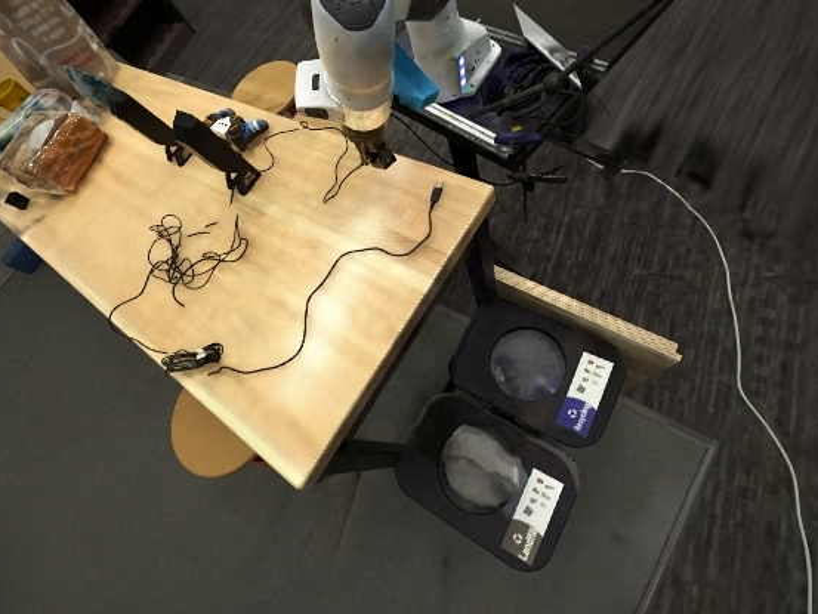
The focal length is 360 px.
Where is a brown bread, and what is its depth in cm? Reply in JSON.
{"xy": [36, 163], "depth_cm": 88.5}
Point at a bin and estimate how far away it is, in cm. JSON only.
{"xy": [463, 463], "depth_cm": 89.8}
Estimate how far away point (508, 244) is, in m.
1.665
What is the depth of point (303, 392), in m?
0.585
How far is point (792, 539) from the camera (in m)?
1.090
